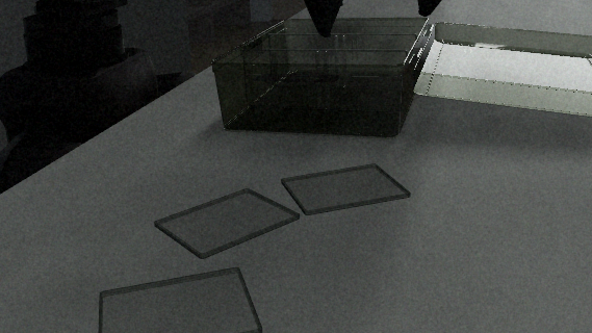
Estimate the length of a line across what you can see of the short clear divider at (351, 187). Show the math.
Actual size ≈ 5.3 cm
Endpoints: (291, 197), (396, 180)
Size in the image = √((396 − 291)² + (197 − 180)²) = 106 px
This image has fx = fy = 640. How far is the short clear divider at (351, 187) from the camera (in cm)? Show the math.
Depth = focal length × actual size / size in the image = 640 × 5.3 / 106 = 32.0 cm
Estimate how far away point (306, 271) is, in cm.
23.5
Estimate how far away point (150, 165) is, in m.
0.35
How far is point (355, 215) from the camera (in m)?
0.28
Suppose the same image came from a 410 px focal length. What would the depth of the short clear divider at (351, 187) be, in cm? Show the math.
Depth = focal length × actual size / size in the image = 410 × 5.3 / 106 = 20.5 cm
